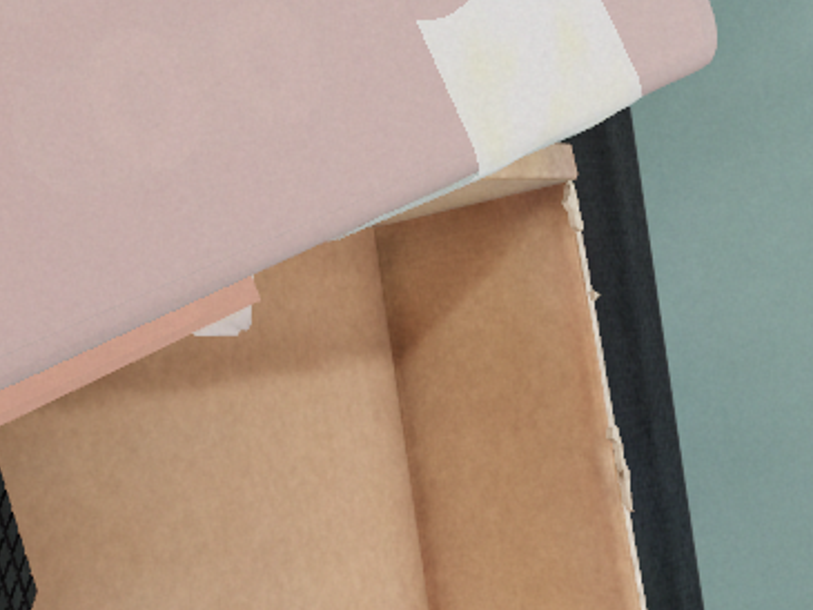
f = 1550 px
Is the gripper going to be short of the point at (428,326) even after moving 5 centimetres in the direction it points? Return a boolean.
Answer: true
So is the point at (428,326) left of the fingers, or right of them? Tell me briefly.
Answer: Relative to the gripper, the point at (428,326) is on the left.
